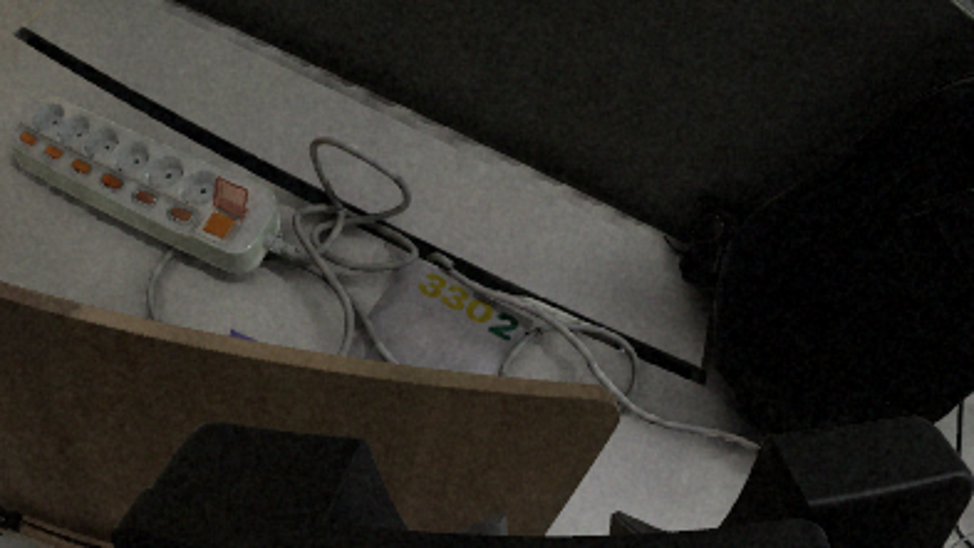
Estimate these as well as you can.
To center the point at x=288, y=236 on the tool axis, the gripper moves 24.7 centimeters to the left and 6.2 centimeters down.
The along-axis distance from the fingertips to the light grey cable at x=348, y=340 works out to 26.2 centimeters.
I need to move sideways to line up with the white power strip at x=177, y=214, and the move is 31.8 centimeters to the left.
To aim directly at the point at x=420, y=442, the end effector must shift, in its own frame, down.
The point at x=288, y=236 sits 44.0 centimeters from the gripper's fingertips.
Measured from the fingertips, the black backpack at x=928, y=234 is 40.3 centimeters away.
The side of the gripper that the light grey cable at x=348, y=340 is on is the left.
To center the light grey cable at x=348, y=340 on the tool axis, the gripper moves 16.1 centimeters to the left and 10.9 centimeters down.
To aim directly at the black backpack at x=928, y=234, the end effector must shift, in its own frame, down.
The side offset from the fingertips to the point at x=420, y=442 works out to 6.1 centimeters to the left.
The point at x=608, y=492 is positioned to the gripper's right.
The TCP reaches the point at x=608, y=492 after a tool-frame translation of 4.9 centimeters to the right, 26.1 centimeters down and 25.3 centimeters forward.
